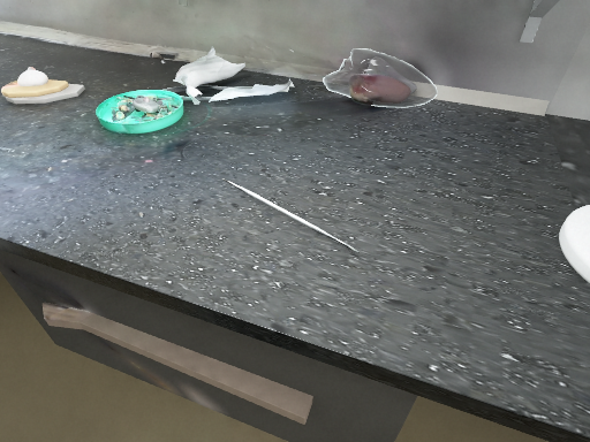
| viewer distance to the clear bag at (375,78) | 53.8 cm. |
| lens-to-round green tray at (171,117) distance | 49.3 cm. |
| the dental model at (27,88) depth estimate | 55.3 cm. |
